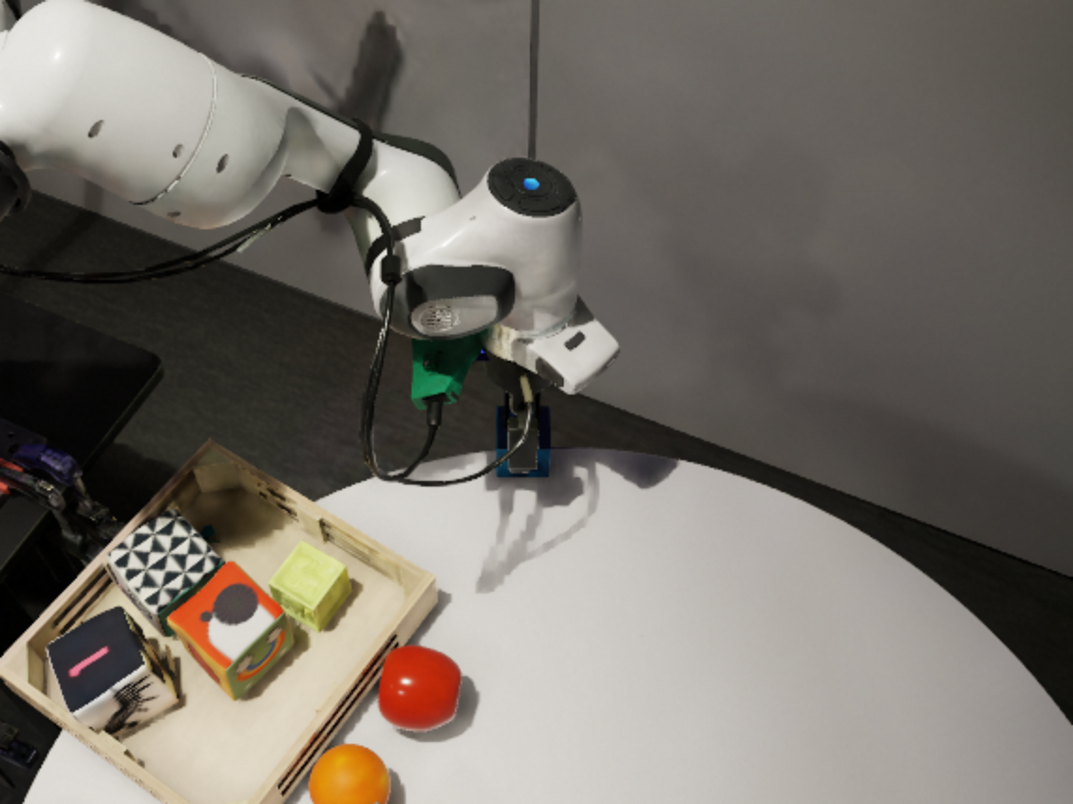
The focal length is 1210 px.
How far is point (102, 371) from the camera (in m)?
1.31
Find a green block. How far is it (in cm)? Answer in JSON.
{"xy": [299, 583], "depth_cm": 113.4}
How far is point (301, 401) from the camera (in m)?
2.23
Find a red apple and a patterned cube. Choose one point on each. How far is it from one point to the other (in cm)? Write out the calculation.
Red apple: pixel (429, 677), depth ≈ 106.4 cm
Patterned cube: pixel (222, 615), depth ≈ 108.8 cm
Offset in the image plane ≈ 19.4 cm
Depth offset = 108.8 − 106.4 = 2.4 cm
Straight-line distance = √(offset in the image plane² + depth offset²) = √(19.4² + 2.4²) = 19.5 cm
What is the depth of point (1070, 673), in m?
1.91
